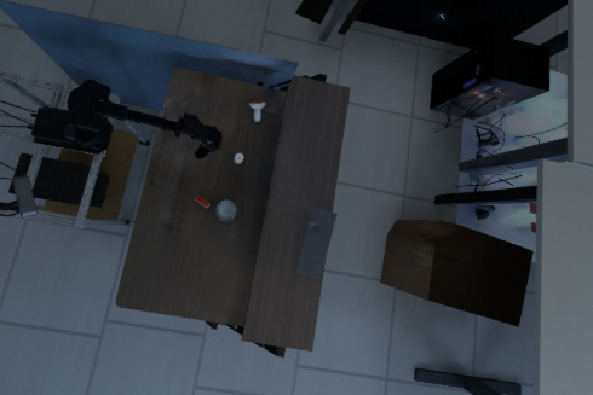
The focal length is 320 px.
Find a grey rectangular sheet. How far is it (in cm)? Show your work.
Location: (316, 256)
Edges: (307, 276), (325, 210)
Size in the image = √((325 − 307)² + (276 − 210)²) = 68 px
Real size ≈ 19.9 cm
Distance = focal length × real size ÷ size in the image = 320 × 19.9 ÷ 68 = 93.6 cm
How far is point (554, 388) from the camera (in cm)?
109.1
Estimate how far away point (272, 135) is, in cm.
112.1
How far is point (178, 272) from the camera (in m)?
1.01
